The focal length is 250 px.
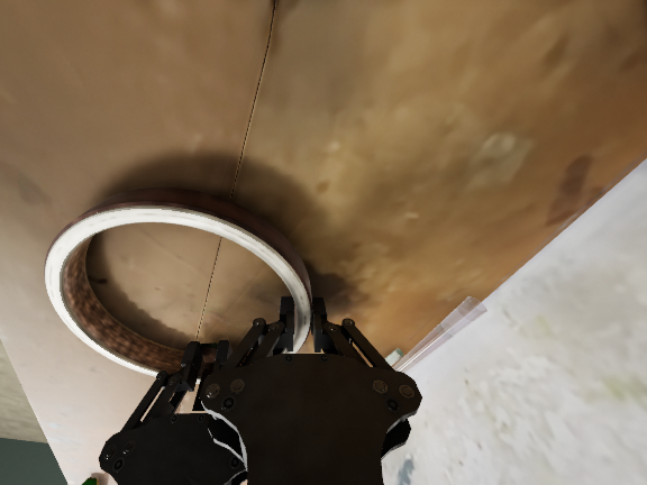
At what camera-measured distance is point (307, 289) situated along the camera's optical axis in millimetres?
148

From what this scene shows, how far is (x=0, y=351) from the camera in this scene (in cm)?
87.8

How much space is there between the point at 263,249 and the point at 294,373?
59 mm

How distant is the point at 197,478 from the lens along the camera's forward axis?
123mm

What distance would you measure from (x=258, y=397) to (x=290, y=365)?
0.064 feet

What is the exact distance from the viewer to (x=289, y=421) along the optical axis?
0.093 meters

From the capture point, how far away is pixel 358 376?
11.3 cm

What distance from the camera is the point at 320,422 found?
94mm

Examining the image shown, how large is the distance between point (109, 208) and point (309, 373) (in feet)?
0.392

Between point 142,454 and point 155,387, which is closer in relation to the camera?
point 142,454

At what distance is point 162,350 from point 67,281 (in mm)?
94

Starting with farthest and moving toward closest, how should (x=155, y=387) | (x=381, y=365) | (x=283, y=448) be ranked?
(x=155, y=387)
(x=381, y=365)
(x=283, y=448)

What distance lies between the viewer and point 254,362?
11.6 cm

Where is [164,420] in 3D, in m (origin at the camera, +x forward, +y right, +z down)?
(0.139, -0.097, 0.107)

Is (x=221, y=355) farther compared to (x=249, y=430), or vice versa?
(x=221, y=355)

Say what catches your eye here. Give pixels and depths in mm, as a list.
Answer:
- large round ring [66, 286]: 128 mm
- clear plastic tube [445, 327]: 206 mm

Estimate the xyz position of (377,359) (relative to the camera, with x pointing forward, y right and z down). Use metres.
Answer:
(0.127, 0.024, 0.055)

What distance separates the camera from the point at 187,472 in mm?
124
